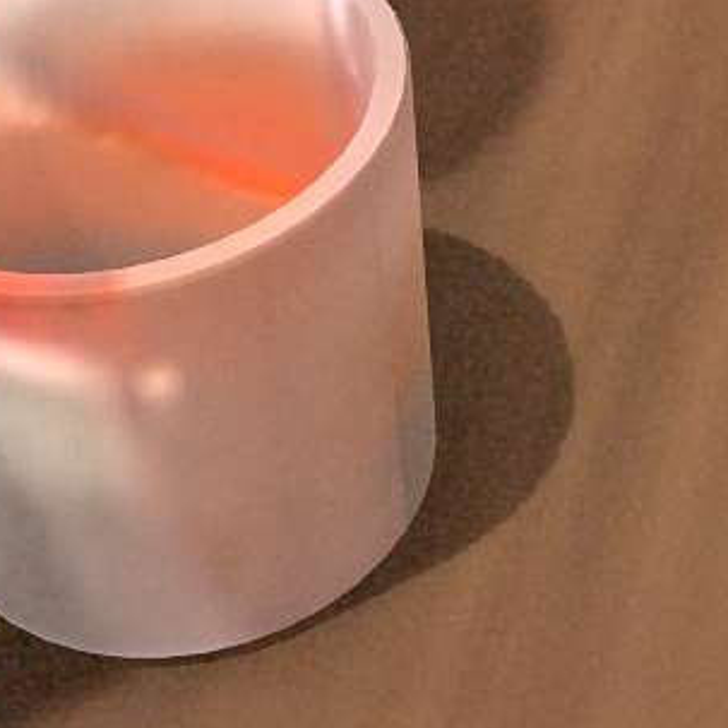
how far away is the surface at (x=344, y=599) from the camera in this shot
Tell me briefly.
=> Roughly 10.4 in from the viewpoint.
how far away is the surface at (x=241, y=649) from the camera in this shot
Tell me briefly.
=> Roughly 10.2 in from the viewpoint.
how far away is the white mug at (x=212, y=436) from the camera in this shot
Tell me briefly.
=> Roughly 9.2 in from the viewpoint.
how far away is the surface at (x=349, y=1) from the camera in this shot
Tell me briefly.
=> Roughly 9.7 in from the viewpoint.
